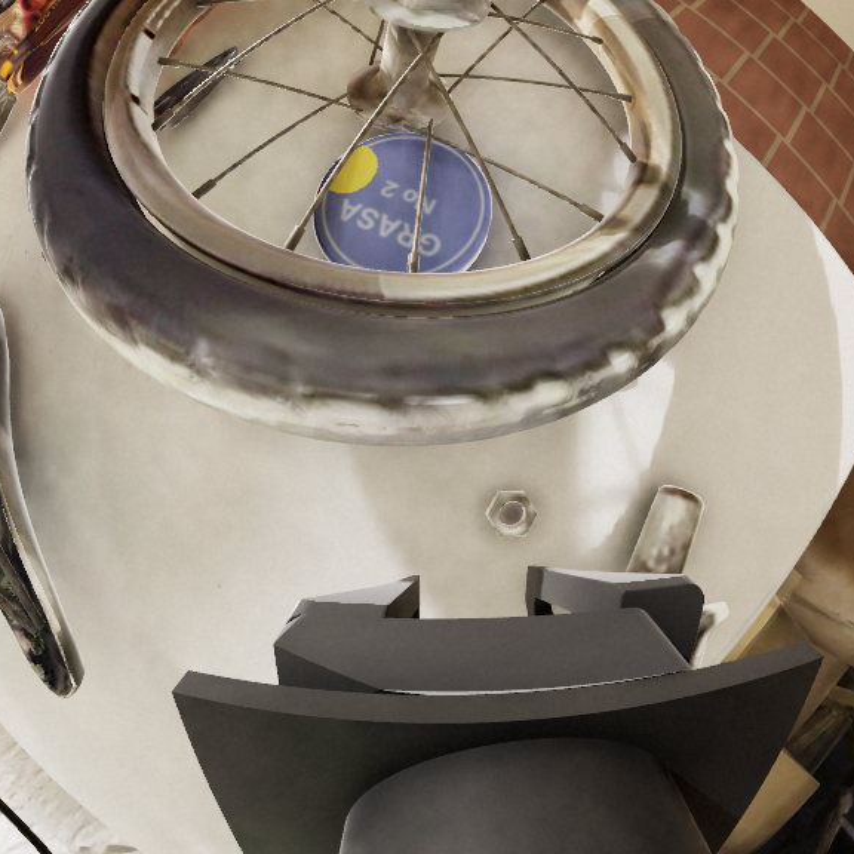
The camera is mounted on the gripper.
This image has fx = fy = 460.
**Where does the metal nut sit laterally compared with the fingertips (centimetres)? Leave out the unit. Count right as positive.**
1.9

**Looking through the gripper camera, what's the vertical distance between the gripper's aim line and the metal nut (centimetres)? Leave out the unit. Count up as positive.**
1.0

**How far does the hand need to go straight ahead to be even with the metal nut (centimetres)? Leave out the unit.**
3.0

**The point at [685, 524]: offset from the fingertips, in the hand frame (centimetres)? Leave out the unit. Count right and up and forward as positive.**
8.9, 1.5, 1.4

